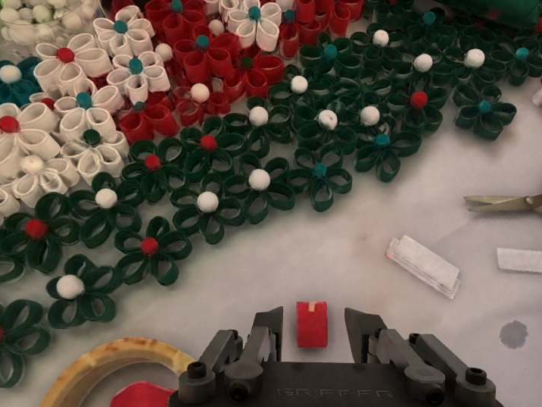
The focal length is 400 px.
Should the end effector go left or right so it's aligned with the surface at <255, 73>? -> left
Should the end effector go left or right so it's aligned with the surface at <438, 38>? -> right
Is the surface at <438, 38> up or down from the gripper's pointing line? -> up
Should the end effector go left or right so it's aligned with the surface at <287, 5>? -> left
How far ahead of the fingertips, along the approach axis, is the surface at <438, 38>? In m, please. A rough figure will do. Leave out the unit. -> 0.11
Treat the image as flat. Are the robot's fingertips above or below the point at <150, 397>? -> above
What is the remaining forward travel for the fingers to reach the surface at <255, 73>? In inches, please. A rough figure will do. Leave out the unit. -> 4
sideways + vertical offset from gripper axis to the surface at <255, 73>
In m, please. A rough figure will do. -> left: 0.04, up: 0.16
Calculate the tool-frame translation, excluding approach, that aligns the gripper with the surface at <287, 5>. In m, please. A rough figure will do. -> left: 0.02, up: 0.21
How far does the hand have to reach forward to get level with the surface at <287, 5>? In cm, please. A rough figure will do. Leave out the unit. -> 11
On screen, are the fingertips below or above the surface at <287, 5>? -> below
